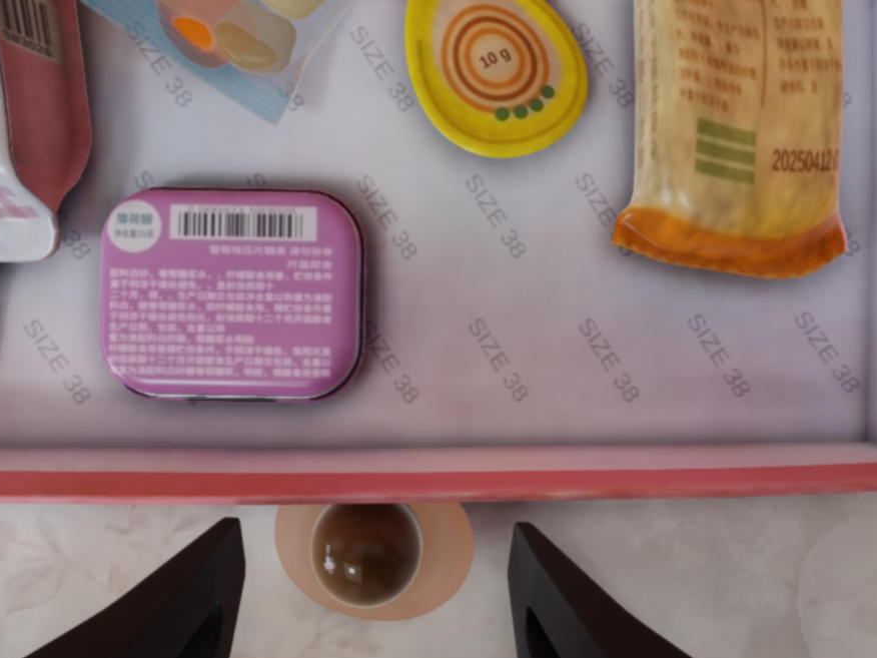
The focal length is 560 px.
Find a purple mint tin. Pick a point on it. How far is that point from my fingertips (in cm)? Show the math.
Where the fingertips would meet: at (377, 545), depth ≈ 10.8 cm
Purple mint tin: at (200, 321), depth ≈ 12.3 cm
Ahead = object depth − fingertip depth = 12.3 − 10.8 = 1.5 cm
Right of the fingertips ≈ -4.0 cm
Down from the fingertips ≈ -4.4 cm
Total distance = √(ahead² + right² + down²) = √(1.5² + (-4.0)² + (-4.4)²) = 6.1 cm
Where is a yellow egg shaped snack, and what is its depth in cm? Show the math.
Pixel: (510, 74)
Opposite edges: (410, 79), (587, 79)
Span in the image = 587 − 410 = 177 px
Physical span ≈ 4.0 cm
Distance = focal length × physical span / span in the image = 560 × 4.0 / 177 = 12.7 cm
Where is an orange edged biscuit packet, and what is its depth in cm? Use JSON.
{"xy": [711, 206], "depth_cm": 11.7}
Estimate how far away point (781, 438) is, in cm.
13.9
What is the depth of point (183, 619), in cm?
7.9
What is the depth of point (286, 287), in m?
0.123
